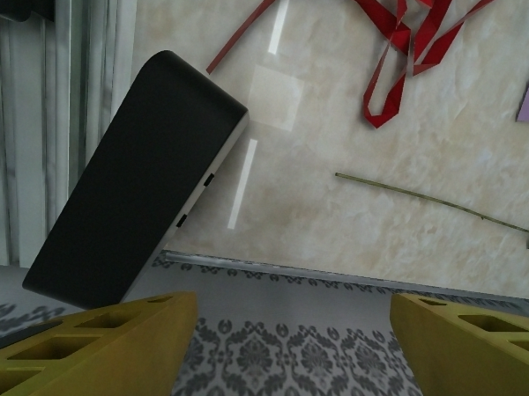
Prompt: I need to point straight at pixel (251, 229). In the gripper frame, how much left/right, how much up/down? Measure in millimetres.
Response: Left: 38 millimetres; down: 22 millimetres

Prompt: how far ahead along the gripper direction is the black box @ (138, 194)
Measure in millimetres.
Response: 17 millimetres

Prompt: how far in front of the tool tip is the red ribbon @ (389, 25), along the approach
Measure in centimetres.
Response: 12.5 centimetres

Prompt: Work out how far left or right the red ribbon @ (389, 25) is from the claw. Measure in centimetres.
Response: Right: 9.2 centimetres

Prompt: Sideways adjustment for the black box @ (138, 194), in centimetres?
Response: Left: 6.8 centimetres

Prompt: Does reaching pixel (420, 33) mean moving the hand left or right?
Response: Right

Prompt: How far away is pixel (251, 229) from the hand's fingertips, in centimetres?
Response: 14.7 centimetres

